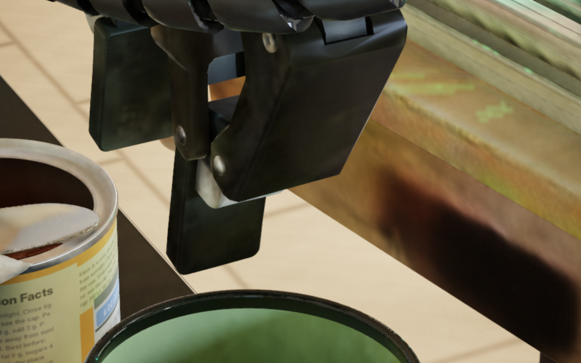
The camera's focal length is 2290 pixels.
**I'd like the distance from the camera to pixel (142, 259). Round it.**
33 inches

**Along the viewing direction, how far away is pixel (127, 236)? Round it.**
33 inches

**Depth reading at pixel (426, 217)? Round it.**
39 inches

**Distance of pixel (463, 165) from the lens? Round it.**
38 inches

